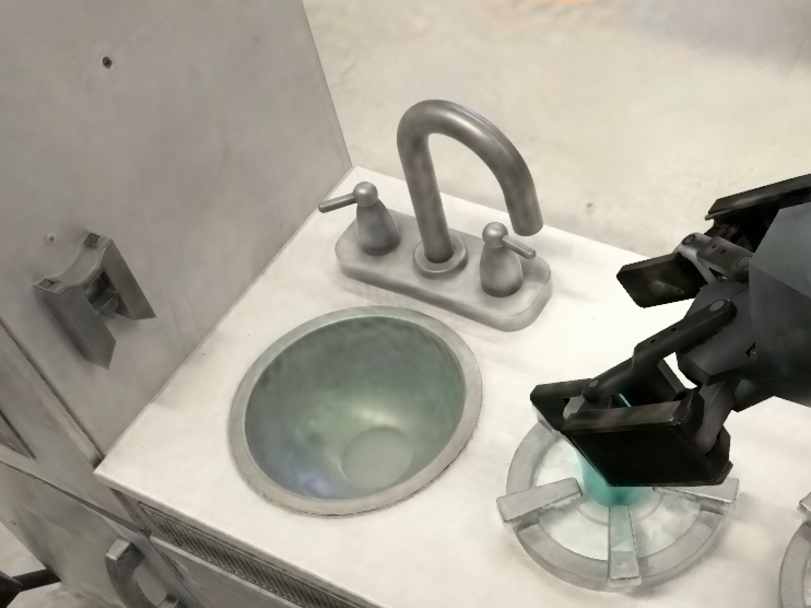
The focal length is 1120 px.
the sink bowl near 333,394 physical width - 6.4 inches.
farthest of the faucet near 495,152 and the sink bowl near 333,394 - The sink bowl.
